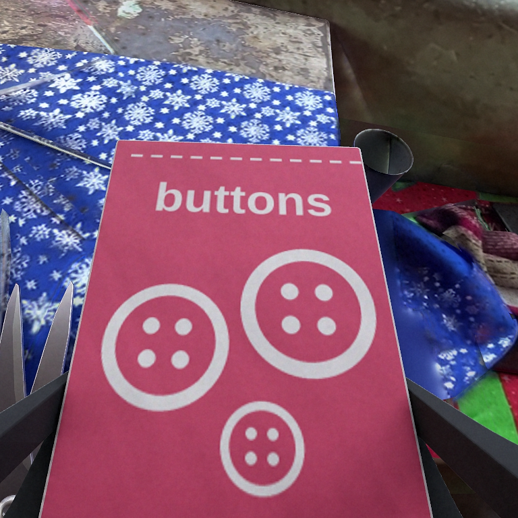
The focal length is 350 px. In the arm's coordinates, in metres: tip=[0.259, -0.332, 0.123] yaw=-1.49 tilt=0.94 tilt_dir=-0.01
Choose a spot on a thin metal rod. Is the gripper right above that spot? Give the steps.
Thin metal rod: pixel (63, 147)
Spot straight below the gripper: (214, 406)
Offset right in the picture ≈ -0.117 m
Offset up in the picture ≈ 0.175 m
Picture right, in the arm's axes = (cos(yaw), sin(yaw)) = (cos(-1.49), sin(-1.49)) = (0.081, -0.997)
Picture up, in the arm's axes = (-sin(yaw), cos(yaw)) = (0.997, 0.081)
Move = offset right × picture right + offset up × picture up = -0.117 × (0.081, -0.997) + 0.175 × (0.997, 0.081) = (0.165, 0.131) m
Goal = tip + move = (0.259, -0.332) + (0.165, 0.131) = (0.424, -0.201) m
Length of the move = √(0.165² + 0.131²) = 0.211 m
Lined up (within 0.02 m)? 0.211 ≥ 0.02, so no
